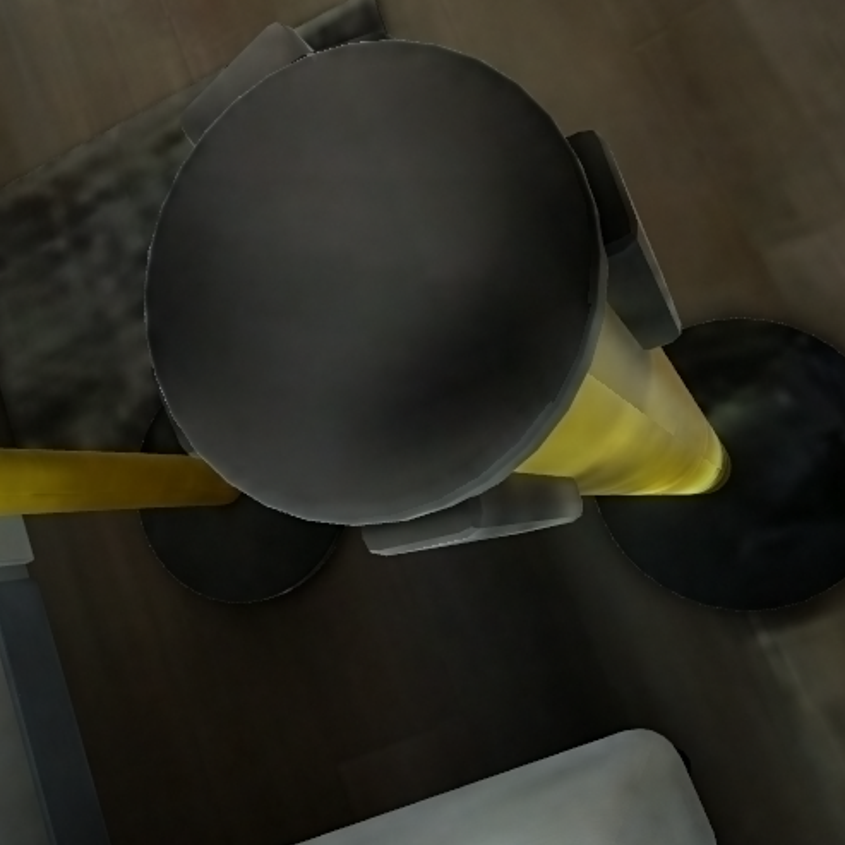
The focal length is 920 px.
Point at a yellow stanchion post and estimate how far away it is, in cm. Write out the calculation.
Pixel: (379, 215)
Opposite edges: (486, 538), (575, 133)
Apparent size = sqrt((575 - 486)**2 + (538 - 133)**2) = 415 px
Physical size ~ 5.7 cm
Depth = focal length * physical size / apparent size = 920 * 5.7 / 415 = 12.6 cm
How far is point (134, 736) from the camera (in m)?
1.248
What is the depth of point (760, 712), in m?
0.989
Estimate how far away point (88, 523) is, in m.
1.312
